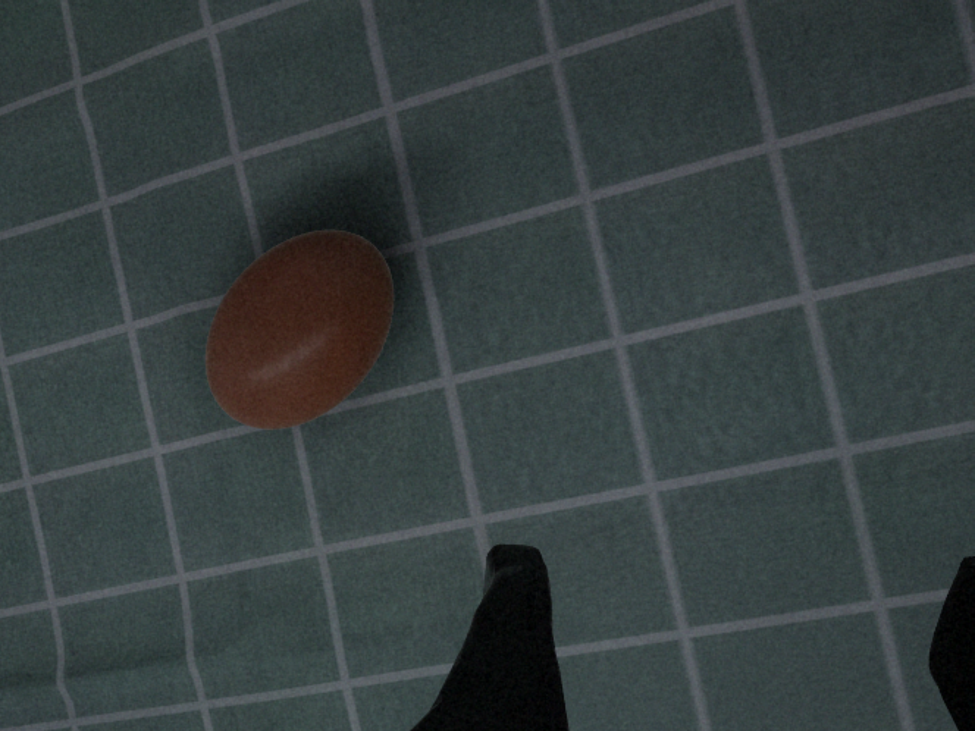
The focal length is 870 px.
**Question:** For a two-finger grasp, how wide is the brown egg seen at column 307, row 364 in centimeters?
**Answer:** 5.7

